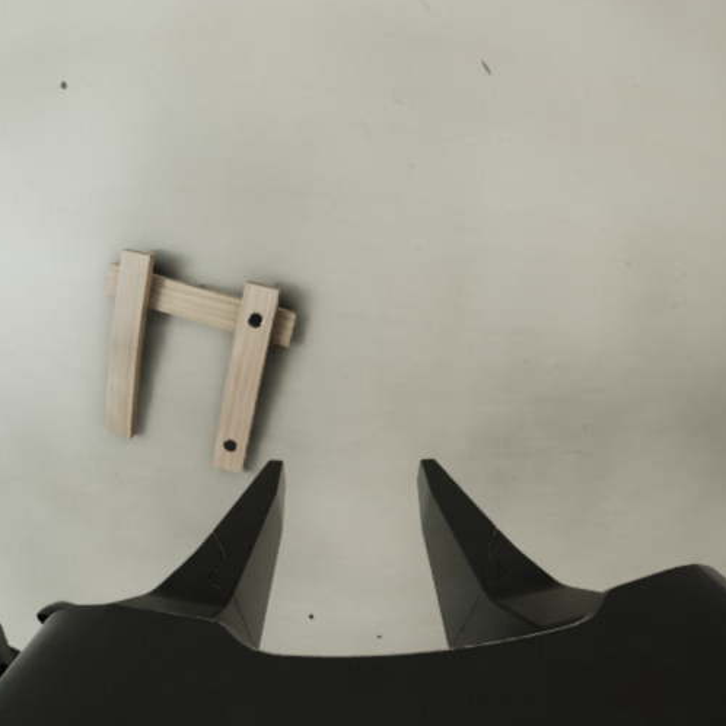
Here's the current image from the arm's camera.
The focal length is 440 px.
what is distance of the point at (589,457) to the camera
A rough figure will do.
Looks like 0.26 m.
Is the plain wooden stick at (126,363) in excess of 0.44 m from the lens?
no
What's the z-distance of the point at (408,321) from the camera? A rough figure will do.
I'd estimate 0.24 m.
